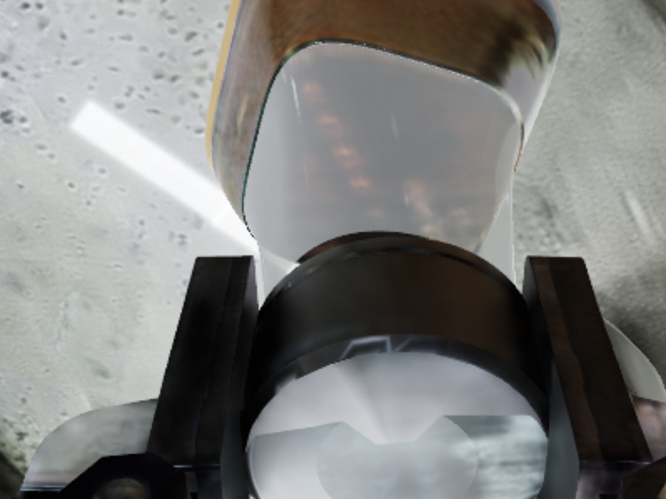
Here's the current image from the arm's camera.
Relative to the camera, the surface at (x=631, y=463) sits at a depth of 8.6 cm.
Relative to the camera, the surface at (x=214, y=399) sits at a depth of 9.4 cm.
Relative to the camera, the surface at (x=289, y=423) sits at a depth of 10.1 cm.
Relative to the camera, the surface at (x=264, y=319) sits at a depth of 11.2 cm.
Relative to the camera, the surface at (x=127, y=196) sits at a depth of 33.5 cm.
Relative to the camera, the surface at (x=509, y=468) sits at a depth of 10.4 cm.
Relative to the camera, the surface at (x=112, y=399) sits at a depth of 38.6 cm.
